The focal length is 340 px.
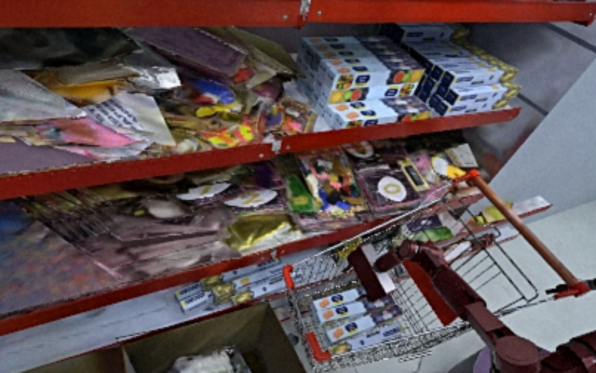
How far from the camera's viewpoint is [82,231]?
35.52 inches

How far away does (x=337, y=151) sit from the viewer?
1.273 metres

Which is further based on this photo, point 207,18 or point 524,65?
point 524,65

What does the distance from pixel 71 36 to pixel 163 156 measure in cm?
32.4

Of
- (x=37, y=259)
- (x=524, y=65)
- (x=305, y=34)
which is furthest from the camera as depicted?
(x=524, y=65)

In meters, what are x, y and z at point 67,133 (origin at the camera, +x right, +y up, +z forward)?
(-0.462, 0.098, 0.674)

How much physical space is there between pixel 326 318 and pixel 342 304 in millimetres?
99

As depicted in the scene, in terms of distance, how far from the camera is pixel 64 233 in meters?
0.908

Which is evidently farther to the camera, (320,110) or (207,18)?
(320,110)

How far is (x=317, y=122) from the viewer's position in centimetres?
103.9

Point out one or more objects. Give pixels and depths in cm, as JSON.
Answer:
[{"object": "plastic packet", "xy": [221, 246], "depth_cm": 97.4}, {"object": "number packet", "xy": [388, 191], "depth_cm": 126.0}]

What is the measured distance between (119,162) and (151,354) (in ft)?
2.390

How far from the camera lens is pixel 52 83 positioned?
0.738 meters

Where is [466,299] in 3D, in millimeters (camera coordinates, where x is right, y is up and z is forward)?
(330, -231, 683)

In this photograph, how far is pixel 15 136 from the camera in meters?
0.685

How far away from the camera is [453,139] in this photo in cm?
161.2

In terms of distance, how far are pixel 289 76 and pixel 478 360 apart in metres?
1.311

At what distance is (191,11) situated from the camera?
589 millimetres
